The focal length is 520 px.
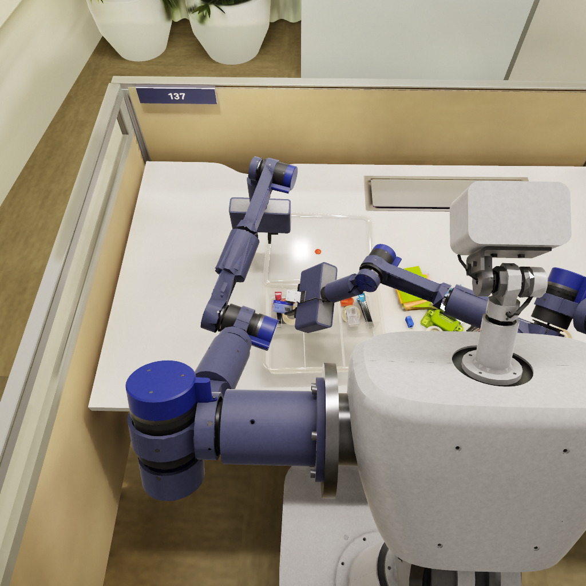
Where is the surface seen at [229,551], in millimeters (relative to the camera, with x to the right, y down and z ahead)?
(-210, 860, 1724)

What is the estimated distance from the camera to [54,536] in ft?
3.657

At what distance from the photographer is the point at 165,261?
143.9cm

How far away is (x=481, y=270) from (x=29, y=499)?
0.940 m

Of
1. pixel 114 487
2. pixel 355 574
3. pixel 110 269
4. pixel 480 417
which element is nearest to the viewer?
pixel 480 417

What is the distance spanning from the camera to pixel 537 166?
1.617 m

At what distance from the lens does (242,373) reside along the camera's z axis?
1.262 m

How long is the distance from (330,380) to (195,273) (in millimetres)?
871

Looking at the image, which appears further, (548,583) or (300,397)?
(548,583)

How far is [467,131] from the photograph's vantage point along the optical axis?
5.061ft

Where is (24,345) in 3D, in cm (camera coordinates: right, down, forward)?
(-52.1, 10.2, 100.6)

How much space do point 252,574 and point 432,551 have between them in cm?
125.7

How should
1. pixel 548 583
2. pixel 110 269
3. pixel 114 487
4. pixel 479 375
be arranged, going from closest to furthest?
pixel 479 375, pixel 110 269, pixel 114 487, pixel 548 583

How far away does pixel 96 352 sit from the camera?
4.340 feet

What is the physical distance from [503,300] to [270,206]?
2.564ft

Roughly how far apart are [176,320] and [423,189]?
82.5 cm

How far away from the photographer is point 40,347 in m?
1.029

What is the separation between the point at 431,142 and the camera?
1.583 metres

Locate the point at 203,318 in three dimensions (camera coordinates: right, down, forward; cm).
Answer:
(-17.2, 4.9, 99.7)

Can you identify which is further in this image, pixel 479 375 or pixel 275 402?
pixel 275 402

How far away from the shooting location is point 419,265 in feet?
4.675

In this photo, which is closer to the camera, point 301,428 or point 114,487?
point 301,428

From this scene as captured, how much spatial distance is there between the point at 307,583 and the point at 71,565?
60.2 centimetres
